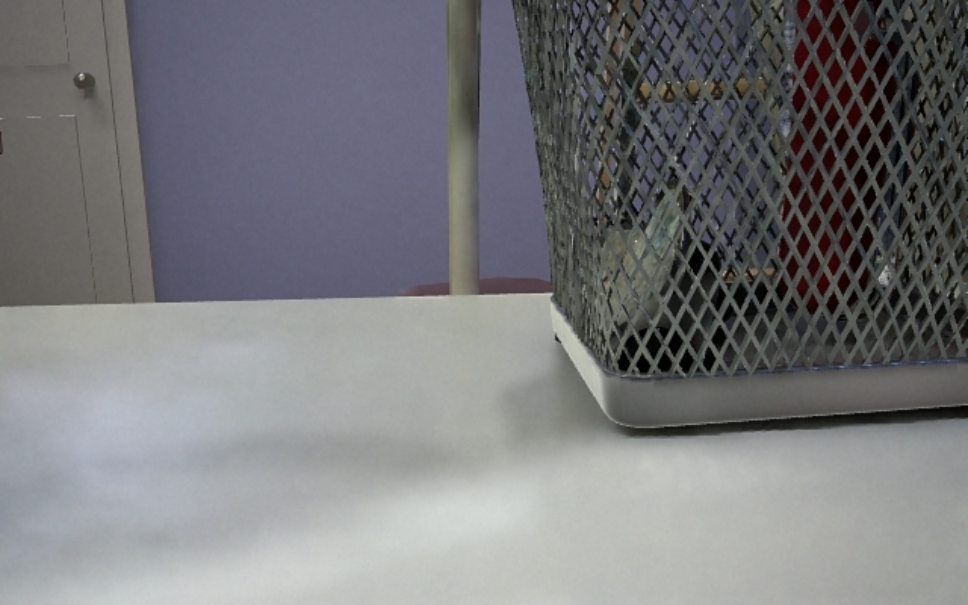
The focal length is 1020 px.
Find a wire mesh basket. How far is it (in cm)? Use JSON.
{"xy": [758, 369], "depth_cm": 13.8}
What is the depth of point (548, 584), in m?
0.098
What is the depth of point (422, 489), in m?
0.124
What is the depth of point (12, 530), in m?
0.117
